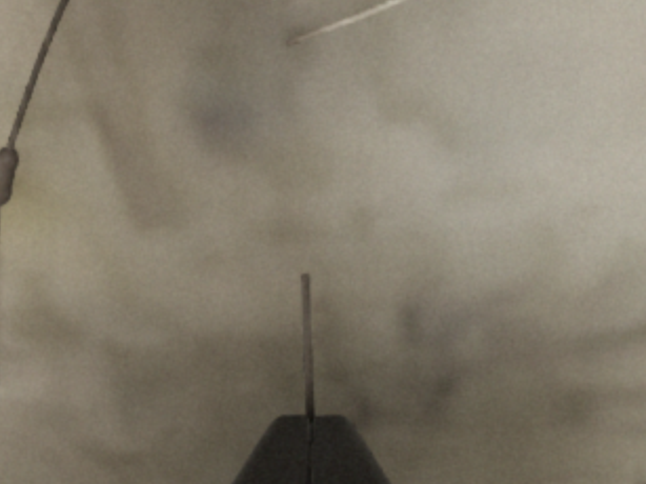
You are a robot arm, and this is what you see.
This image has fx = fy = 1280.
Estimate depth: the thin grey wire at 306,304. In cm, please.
I'd estimate 10.3 centimetres.

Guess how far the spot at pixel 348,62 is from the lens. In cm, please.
Maybe 13.5 centimetres.

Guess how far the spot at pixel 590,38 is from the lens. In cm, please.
The depth is 13.4 centimetres.

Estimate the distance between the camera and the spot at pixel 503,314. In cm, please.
15.1 centimetres.

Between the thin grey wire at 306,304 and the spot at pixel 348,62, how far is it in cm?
approx 4.0 centimetres

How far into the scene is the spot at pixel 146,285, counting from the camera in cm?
Looks like 14.9 centimetres.

